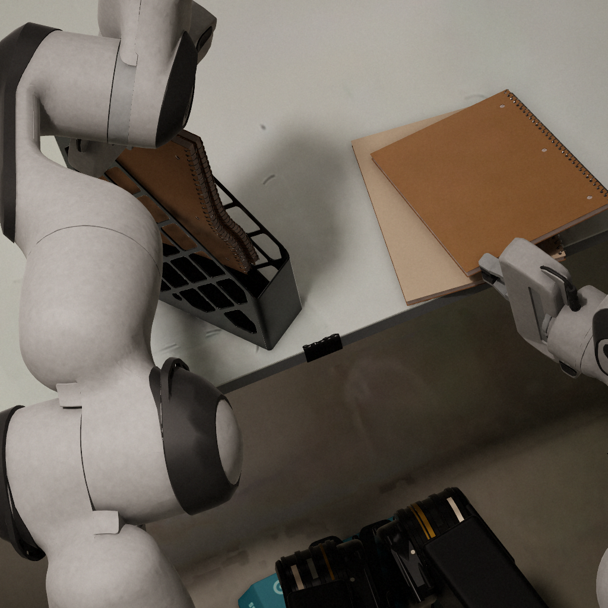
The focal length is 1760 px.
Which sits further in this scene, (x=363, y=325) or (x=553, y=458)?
(x=553, y=458)

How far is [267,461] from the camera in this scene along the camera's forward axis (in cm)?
285.7

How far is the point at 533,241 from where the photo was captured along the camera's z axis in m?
2.025

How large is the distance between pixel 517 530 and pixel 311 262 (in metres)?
0.769

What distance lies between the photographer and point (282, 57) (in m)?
2.347

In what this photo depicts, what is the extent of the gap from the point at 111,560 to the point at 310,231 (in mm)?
914

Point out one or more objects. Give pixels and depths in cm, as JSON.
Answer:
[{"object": "brown spiral book", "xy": [533, 177], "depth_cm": 209.8}, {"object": "black book holder", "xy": [209, 298], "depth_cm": 206.0}]

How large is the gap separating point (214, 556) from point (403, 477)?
1.060ft

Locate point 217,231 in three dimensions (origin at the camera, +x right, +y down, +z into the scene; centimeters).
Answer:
(-9.4, -7.9, 192.3)

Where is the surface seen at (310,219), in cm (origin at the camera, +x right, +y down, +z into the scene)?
(0.8, -10.5, 218.1)

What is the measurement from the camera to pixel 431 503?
7.062ft

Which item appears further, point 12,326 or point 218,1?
point 218,1

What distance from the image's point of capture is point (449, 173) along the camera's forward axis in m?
2.139

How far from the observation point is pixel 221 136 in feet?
7.490

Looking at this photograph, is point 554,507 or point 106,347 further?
point 554,507

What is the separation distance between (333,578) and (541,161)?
1.830 ft

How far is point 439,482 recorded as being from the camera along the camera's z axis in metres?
2.786

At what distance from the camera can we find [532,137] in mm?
2149
